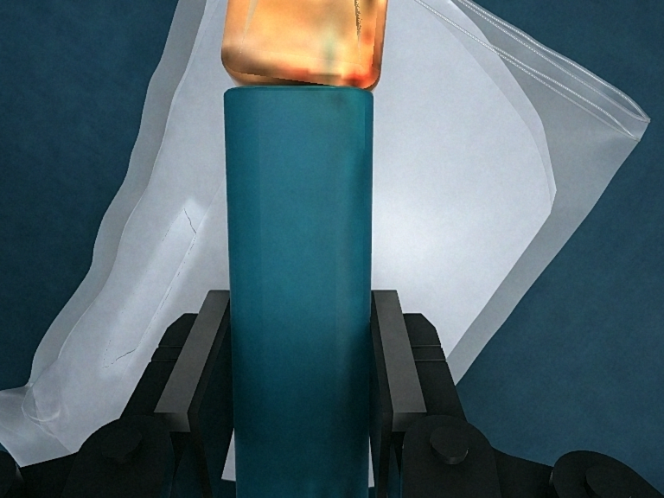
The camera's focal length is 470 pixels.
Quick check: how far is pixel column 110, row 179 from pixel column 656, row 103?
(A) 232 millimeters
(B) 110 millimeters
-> (A)
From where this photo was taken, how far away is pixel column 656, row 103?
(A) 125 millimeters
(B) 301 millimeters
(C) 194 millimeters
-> (C)
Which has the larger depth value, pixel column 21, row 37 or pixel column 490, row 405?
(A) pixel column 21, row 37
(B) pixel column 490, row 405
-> (B)
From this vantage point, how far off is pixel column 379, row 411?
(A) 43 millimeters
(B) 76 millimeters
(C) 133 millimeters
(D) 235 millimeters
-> (B)
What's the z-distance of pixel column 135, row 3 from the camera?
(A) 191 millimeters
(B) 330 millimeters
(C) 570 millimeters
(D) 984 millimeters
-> (A)
